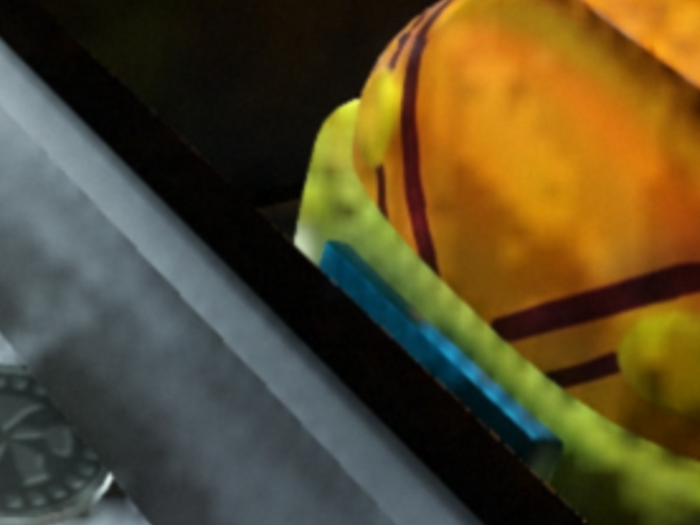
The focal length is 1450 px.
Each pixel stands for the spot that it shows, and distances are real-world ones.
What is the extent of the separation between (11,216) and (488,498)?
0.259ft

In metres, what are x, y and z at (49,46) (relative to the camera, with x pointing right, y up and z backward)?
(-0.026, 0.018, -0.124)

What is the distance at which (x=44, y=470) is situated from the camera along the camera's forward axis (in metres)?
0.154

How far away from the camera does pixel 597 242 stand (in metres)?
0.120

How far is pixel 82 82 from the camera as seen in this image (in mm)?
120

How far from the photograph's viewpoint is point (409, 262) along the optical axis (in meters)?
0.136

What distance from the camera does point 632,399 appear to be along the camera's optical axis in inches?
4.81

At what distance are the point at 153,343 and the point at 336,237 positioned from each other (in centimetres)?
2.2

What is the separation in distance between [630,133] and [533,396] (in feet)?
0.079

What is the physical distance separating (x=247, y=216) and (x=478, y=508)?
1.23 inches

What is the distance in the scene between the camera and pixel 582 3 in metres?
0.126

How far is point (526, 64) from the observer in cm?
12.5

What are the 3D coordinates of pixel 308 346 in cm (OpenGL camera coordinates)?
(-0.3, -0.6, -9.8)

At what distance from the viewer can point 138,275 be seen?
0.426 ft

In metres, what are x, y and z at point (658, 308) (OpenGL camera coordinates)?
(0.025, -0.004, -0.118)

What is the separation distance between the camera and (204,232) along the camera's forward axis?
0.106m
